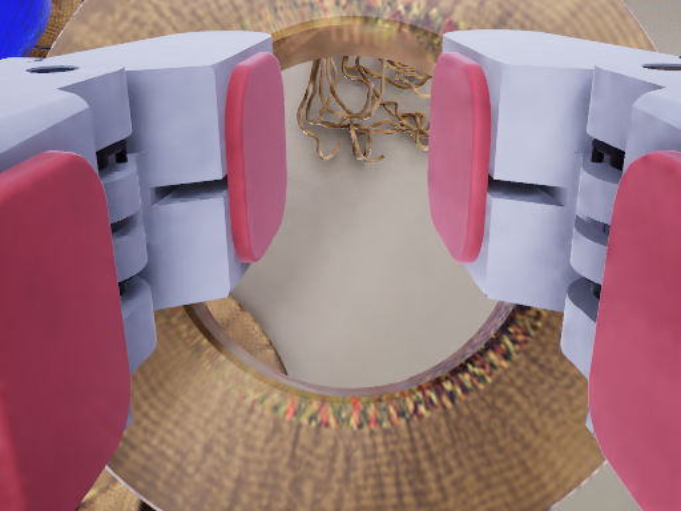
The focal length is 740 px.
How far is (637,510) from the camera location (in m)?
0.347

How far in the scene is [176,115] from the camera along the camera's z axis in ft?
0.321

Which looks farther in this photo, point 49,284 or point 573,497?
point 573,497

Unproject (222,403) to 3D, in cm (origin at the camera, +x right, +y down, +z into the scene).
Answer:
(-2.2, 2.8, 13.7)

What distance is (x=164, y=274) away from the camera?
0.105 m

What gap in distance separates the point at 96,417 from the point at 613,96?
0.063 metres

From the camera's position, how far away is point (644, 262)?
6.2 cm

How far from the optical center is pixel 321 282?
1.170ft

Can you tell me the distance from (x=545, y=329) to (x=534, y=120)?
0.053m

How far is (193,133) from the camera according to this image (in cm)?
10.0

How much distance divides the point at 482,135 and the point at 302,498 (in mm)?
74

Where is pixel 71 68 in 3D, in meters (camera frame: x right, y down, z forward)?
(-0.032, -0.022, 0.087)

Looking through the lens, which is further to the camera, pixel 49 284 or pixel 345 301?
pixel 345 301

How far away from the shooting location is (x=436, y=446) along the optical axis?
0.444ft

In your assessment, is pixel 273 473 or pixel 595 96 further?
pixel 273 473

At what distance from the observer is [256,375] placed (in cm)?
13.8

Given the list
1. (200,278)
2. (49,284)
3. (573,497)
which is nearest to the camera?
(49,284)

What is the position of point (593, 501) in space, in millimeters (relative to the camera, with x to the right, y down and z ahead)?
(120, 116, 347)

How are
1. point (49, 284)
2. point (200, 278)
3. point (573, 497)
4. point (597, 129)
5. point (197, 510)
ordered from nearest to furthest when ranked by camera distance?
point (49, 284) → point (597, 129) → point (200, 278) → point (197, 510) → point (573, 497)

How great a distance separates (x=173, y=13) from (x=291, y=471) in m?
0.091

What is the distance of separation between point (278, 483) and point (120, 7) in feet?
0.317

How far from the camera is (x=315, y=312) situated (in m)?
0.355
